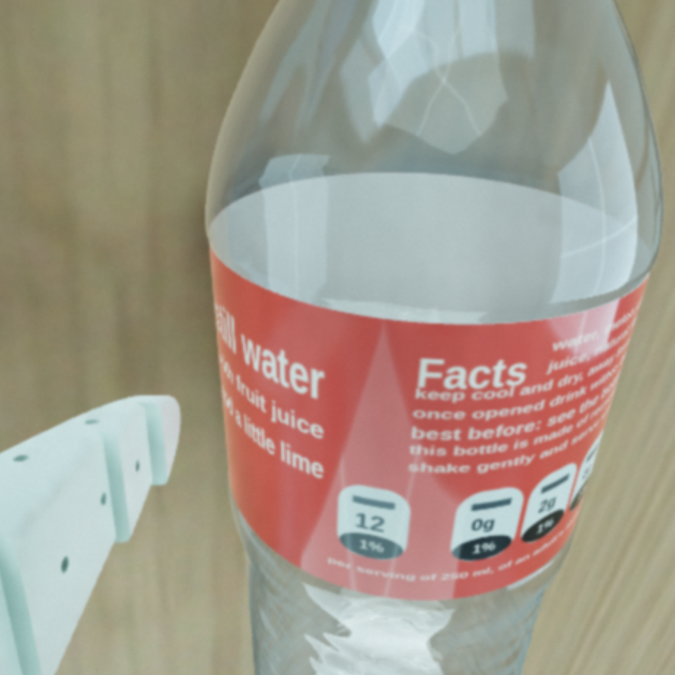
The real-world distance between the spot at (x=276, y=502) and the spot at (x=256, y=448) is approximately 9 millimetres.
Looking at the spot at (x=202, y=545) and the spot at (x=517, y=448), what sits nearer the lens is the spot at (x=517, y=448).
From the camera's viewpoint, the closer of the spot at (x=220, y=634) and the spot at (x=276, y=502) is the spot at (x=276, y=502).
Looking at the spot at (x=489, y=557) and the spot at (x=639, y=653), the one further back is the spot at (x=639, y=653).
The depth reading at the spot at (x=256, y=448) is 89 millimetres.
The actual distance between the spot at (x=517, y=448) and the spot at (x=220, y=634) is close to 133 millimetres.
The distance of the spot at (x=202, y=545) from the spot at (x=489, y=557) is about 92 millimetres.
